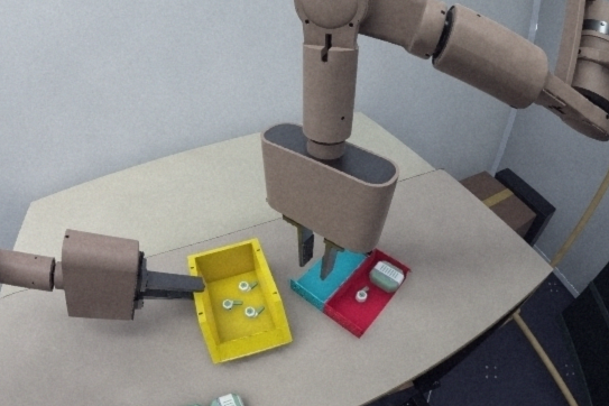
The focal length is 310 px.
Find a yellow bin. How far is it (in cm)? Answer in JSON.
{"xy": [220, 340], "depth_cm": 43.0}
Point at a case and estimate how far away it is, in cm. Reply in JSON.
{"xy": [393, 277], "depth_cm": 46.9}
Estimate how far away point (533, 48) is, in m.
0.170
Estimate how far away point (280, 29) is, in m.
0.733
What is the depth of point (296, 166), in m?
0.299
